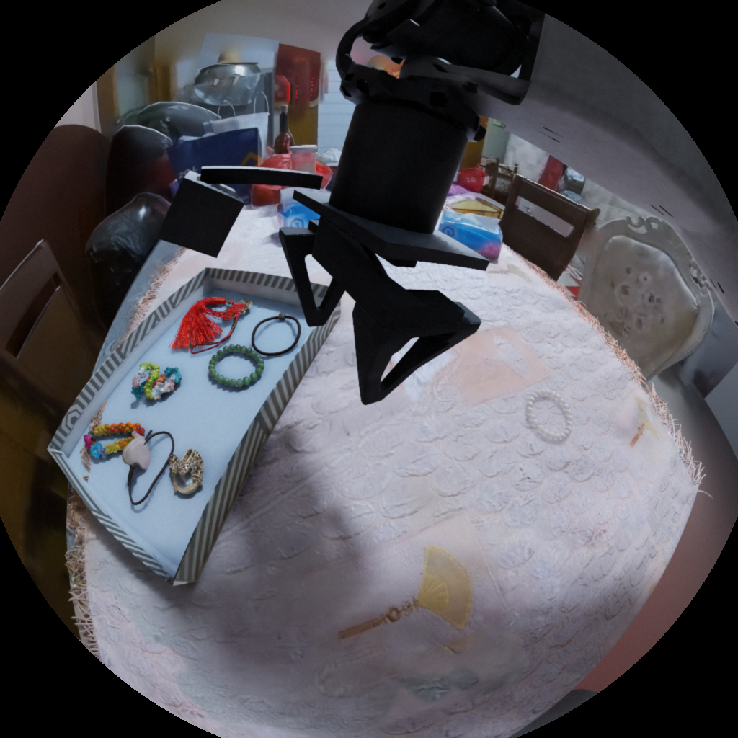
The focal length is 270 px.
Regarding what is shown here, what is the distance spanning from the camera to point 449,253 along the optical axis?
0.100 meters

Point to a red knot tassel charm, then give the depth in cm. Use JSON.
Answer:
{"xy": [187, 324], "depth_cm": 29.0}

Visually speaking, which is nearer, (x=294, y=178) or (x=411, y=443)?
(x=294, y=178)

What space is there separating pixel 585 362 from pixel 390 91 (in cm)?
41.0

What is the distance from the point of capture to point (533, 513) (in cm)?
18.6

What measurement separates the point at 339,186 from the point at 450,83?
72mm

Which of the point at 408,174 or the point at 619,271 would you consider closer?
the point at 408,174

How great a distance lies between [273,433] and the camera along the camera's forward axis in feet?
0.745

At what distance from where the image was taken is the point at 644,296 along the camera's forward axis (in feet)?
1.641

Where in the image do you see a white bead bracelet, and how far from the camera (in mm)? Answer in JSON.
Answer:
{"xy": [561, 437], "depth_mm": 229}

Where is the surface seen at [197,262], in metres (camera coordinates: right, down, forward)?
(-0.330, -0.205, 0.429)

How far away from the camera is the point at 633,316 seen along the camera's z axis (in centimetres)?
55.1

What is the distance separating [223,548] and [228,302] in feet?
0.982

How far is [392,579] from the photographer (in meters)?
0.155

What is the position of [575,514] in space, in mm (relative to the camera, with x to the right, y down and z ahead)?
(194, 137, 179)

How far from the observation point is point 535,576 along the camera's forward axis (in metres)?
0.148

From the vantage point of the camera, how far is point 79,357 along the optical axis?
47.7cm

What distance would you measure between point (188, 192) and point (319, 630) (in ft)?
0.808

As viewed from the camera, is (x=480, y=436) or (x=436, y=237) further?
(x=480, y=436)

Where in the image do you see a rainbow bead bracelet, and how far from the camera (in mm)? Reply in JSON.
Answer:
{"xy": [99, 432], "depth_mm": 188}

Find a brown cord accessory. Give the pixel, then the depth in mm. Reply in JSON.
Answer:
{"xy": [140, 450], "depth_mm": 180}
